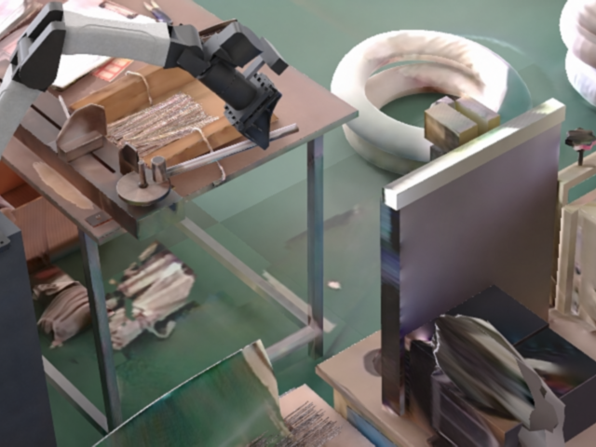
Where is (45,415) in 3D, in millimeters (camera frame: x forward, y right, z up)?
(3546, -490, -373)

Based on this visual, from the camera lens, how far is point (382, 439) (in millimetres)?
2971

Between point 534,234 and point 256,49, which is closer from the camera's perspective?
point 534,234

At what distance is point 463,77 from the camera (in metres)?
4.666

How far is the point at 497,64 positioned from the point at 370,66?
1.062 ft

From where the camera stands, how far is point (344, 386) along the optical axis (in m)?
2.965

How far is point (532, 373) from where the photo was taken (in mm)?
2636

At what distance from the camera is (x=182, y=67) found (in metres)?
3.115

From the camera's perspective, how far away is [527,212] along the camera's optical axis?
2861 mm

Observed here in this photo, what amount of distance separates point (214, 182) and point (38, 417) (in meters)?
0.598

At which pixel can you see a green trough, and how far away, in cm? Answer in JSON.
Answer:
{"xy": [250, 399], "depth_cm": 298.0}

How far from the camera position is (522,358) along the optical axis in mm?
2660

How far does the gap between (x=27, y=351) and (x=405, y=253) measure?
1.001 meters

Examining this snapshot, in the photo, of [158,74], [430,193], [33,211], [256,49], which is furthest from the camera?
[33,211]

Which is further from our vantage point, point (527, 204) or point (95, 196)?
point (95, 196)

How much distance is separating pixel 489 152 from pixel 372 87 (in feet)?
6.356

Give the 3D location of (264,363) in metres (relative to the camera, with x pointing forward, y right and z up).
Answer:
(2.987, -0.054, -0.229)

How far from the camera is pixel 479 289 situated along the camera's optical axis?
113.27 inches
